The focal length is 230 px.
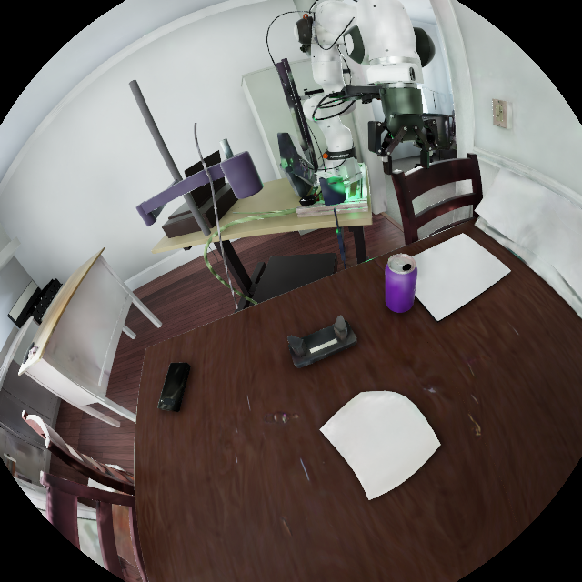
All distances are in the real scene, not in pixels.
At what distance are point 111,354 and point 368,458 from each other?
162.6 centimetres

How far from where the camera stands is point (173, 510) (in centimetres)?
27.1

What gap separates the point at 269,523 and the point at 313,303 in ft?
1.599

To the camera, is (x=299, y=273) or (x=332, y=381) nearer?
(x=332, y=381)

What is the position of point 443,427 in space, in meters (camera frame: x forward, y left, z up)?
(0.278, -0.255, -0.229)

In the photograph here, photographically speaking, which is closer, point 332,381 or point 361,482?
point 361,482

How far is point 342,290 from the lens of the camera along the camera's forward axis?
1.843 feet

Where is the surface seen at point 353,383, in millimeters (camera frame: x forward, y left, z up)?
(395, -116, -172)

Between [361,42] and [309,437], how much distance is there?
0.695 meters

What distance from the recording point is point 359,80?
1.248m

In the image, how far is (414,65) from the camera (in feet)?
0.611

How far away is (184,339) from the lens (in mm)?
608

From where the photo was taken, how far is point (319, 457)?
315 mm

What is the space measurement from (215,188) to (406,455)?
55.17 inches

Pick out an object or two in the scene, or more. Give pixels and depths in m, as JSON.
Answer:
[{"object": "chair", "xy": [132, 496], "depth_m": 0.326}, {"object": "white paper", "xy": [374, 421], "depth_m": 0.330}, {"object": "white rectangular sheet", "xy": [463, 259], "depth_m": 0.490}, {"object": "purple soda can", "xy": [404, 275], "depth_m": 0.384}, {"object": "white folded bag", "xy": [536, 240], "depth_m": 0.365}, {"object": "black holder", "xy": [308, 355], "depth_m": 0.450}]

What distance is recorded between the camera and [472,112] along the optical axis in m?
0.554

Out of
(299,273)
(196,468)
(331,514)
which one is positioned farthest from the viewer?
(299,273)

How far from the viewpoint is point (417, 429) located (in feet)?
0.954
